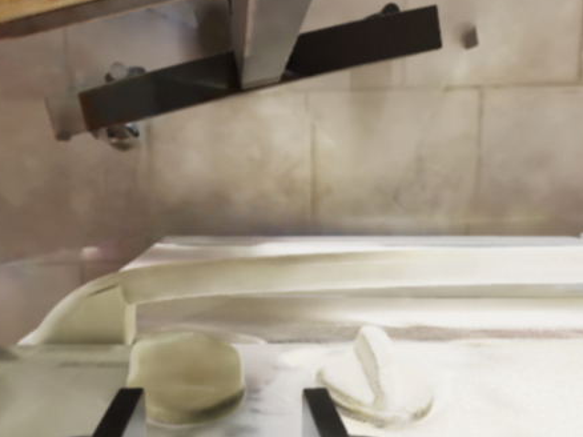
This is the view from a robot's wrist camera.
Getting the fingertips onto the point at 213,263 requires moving 1 cm to the left, 2 cm up and 17 cm forward.
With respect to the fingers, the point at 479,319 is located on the right.
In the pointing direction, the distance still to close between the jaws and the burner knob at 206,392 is 8 cm.
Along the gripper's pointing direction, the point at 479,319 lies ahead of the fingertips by 22 cm.
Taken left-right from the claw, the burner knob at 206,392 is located 1 cm to the left.
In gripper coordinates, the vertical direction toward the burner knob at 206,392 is down.
